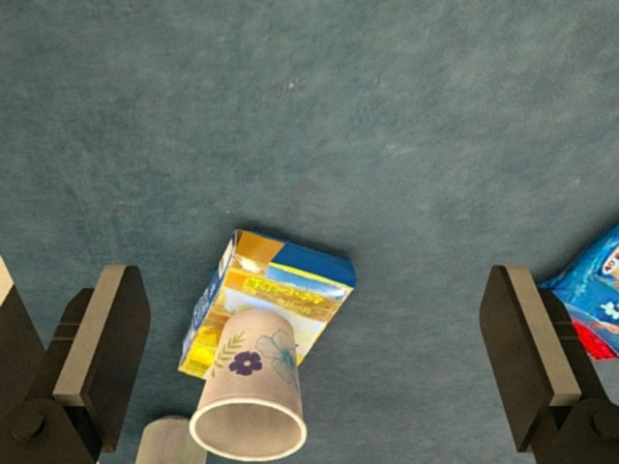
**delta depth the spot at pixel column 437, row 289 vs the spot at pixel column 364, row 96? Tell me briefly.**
About 10.4 cm further away.

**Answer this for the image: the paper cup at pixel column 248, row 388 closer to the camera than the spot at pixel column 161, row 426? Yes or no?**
Yes.

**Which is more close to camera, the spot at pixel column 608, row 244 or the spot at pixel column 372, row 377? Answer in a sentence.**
The spot at pixel column 608, row 244 is nearer.

